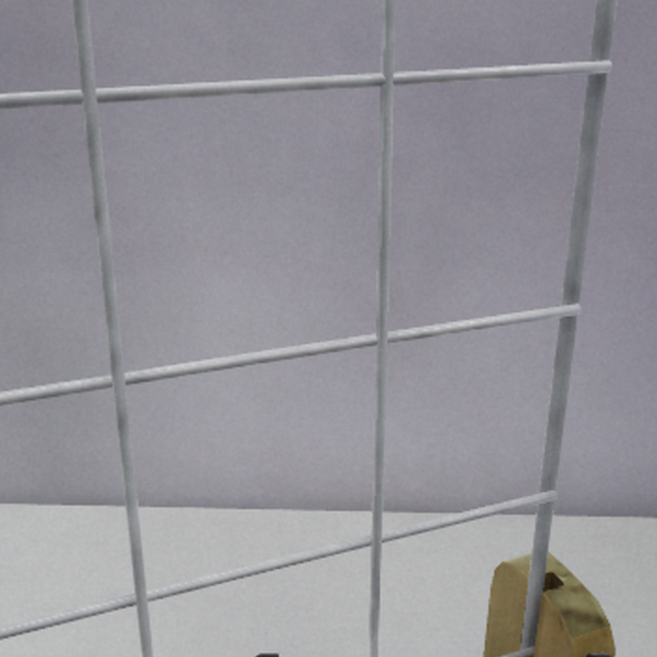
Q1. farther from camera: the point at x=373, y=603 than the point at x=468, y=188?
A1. No

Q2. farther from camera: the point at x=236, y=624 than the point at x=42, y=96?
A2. Yes

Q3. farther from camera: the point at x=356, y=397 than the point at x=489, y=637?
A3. Yes

